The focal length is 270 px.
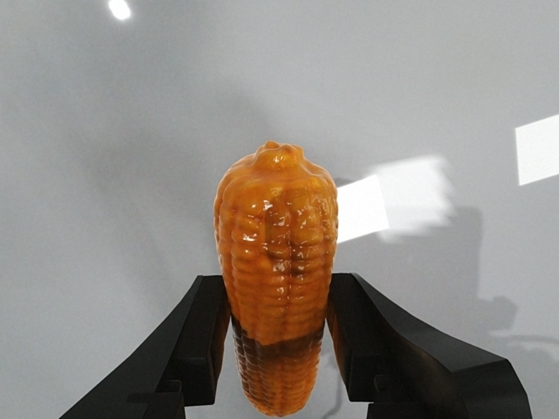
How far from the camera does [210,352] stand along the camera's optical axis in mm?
81

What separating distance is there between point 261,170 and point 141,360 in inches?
2.47

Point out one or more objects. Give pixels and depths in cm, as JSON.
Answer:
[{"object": "orange corn", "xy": [274, 253], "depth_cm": 7.6}]

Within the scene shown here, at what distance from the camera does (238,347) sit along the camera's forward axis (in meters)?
0.106

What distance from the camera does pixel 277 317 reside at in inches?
3.43

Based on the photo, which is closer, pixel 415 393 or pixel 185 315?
pixel 415 393

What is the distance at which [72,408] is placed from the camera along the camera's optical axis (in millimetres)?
60

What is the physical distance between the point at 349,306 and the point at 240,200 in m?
0.055

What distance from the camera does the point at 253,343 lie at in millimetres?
97

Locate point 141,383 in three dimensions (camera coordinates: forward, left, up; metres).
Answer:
(0.067, 0.034, -0.043)

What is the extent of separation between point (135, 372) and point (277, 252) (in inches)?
1.88

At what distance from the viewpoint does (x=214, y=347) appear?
0.272ft

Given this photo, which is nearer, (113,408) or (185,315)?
(113,408)

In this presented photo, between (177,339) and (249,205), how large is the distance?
0.151 ft

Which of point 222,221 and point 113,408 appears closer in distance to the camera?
point 113,408

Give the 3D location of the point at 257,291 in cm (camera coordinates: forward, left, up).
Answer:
(8.3, 0.7, -2.5)

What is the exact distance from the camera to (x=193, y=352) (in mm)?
78

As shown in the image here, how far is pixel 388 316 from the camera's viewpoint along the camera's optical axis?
0.082 meters
